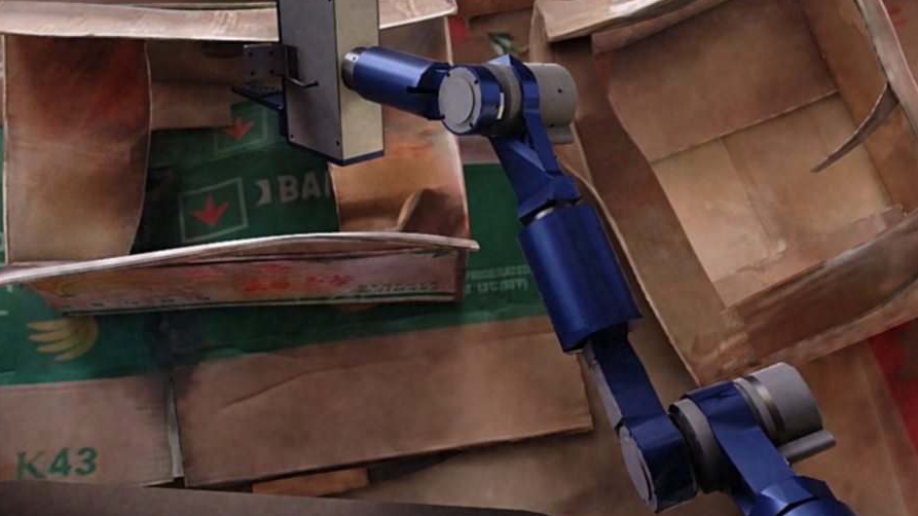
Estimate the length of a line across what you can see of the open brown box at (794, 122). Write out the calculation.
Actual size ≈ 30.5 cm
Edge pixels: (609, 221), (906, 63)
Size in the image = √((906 - 609)² + (221 - 63)²) = 336 px
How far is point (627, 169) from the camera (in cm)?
114.1
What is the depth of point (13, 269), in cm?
106.1
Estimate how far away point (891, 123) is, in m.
1.235
